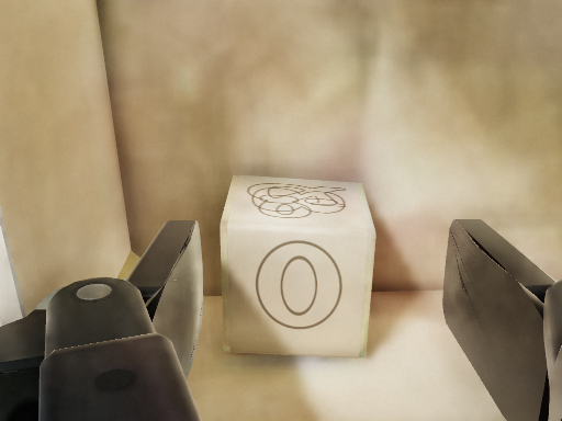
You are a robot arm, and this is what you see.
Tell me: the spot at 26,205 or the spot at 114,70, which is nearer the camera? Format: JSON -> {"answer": "spot at 26,205"}
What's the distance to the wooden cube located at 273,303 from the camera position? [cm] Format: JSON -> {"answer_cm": 12.1}
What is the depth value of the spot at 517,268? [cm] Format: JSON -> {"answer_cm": 9.2}
